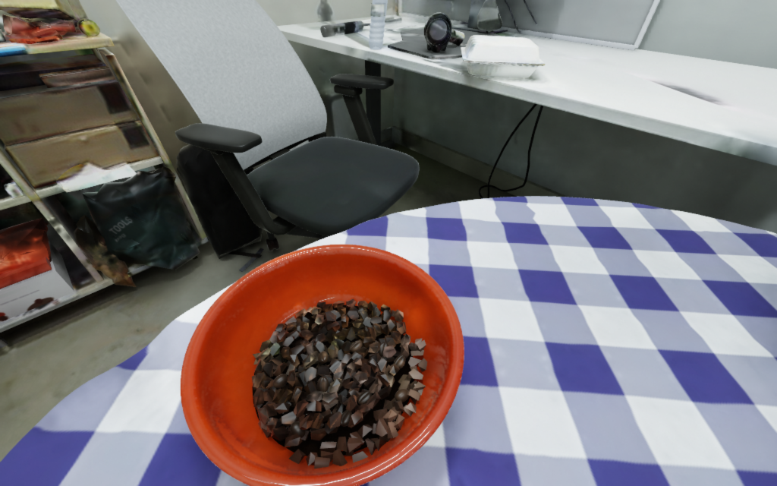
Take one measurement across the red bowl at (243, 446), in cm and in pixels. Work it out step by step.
True span ~ 15.7 cm
Edges: (183, 365), (463, 365)
Span in pixels = 463 - 183 = 280 px
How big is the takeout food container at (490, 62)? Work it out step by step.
True span ~ 19.5 cm
Edges: (462, 54), (539, 58)
Span in pixels = sqrt((539 - 462)**2 + (58 - 54)**2) = 77 px
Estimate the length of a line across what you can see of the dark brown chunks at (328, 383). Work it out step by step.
True span ~ 10.8 cm
Edges: (252, 391), (422, 375)
Span in pixels = sqrt((422 - 252)**2 + (391 - 375)**2) = 171 px
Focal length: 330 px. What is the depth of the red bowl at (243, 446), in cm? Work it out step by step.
Depth = focal length * true span / span in pixels = 330 * 15.7 / 280 = 18.5 cm
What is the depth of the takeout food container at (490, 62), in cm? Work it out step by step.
Depth = focal length * true span / span in pixels = 330 * 19.5 / 77 = 83.6 cm
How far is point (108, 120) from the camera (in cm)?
98.5
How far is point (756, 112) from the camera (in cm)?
67.8
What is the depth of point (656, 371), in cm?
24.4
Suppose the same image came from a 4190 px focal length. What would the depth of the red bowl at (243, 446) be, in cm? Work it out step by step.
Depth = focal length * true span / span in pixels = 4190 * 15.7 / 280 = 234.9 cm
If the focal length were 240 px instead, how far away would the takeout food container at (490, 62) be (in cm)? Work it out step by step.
Depth = focal length * true span / span in pixels = 240 * 19.5 / 77 = 60.8 cm
